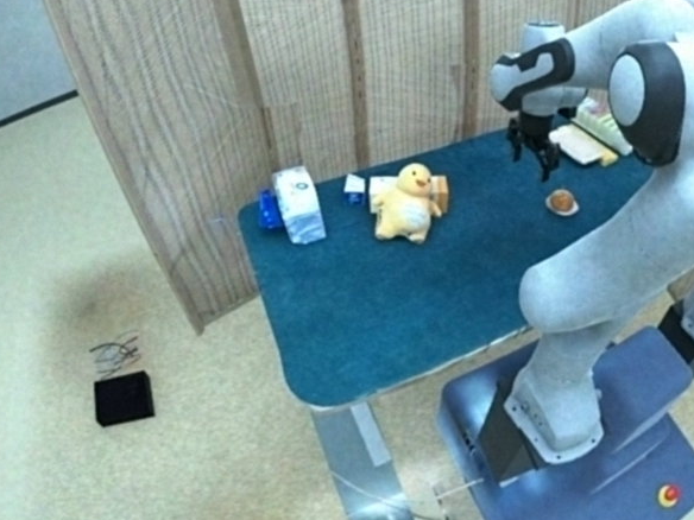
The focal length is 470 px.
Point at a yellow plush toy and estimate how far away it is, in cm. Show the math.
Location: (393, 217)
Edges: (402, 169), (409, 238)
Apparent span = √((409 - 402)² + (238 - 169)²) = 69 px
True span ≈ 17.7 cm
Depth = focal length · true span / apparent span = 470 · 17.7 / 69 = 120.6 cm
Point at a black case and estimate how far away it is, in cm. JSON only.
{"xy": [121, 398], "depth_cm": 172.1}
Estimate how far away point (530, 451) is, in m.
0.718
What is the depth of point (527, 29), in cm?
73.0
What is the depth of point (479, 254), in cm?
111.7
